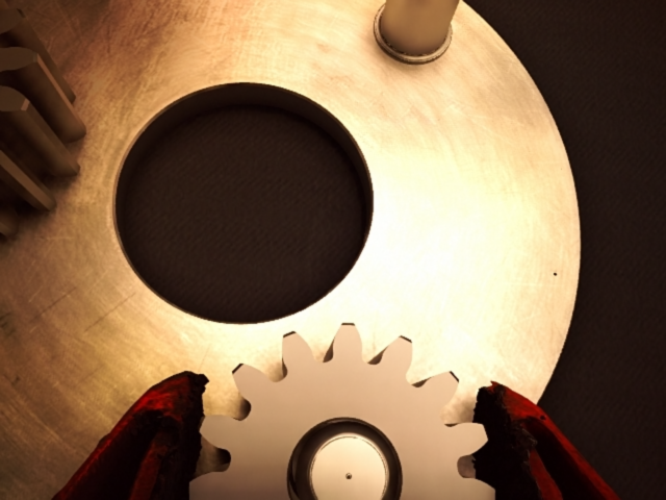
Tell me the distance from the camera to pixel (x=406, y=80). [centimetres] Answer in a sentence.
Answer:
From the look of it, pixel (x=406, y=80) is 13 cm from the camera.
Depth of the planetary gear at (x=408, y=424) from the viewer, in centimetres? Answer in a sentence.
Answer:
In camera coordinates, the planetary gear at (x=408, y=424) has a depth of 8 cm.
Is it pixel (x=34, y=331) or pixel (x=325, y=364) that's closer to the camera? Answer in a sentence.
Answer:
Of pixel (x=34, y=331) and pixel (x=325, y=364), the shallower in depth is pixel (x=325, y=364).
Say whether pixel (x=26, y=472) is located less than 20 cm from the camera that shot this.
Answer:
Yes.
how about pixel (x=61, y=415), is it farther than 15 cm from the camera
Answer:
No.
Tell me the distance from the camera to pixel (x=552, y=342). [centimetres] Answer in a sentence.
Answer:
From where the picture was taken, pixel (x=552, y=342) is about 11 cm away.
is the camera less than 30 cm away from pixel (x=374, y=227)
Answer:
Yes.
